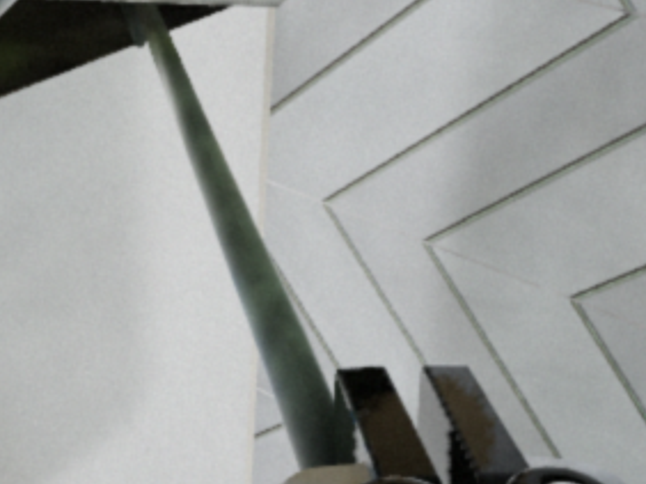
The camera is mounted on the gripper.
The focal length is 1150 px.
depth of the surface at [317, 164] (centimetres) = 64.4
the dark green utensil at pixel [287, 340] depth estimate (centimetres) = 18.5
direct distance the surface at [528, 418]–the dark green utensil at pixel [287, 340] (centimetres) = 46.3
camera depth of the surface at [278, 248] (centimetres) = 68.7
the surface at [621, 326] depth estimate (centimetres) = 57.2
distance camera to the surface at [92, 180] (centimetres) = 54.4
the surface at [443, 170] range from camera (centimetres) = 59.7
true distance the surface at [621, 326] to the surface at [317, 164] (centimetres) = 18.5
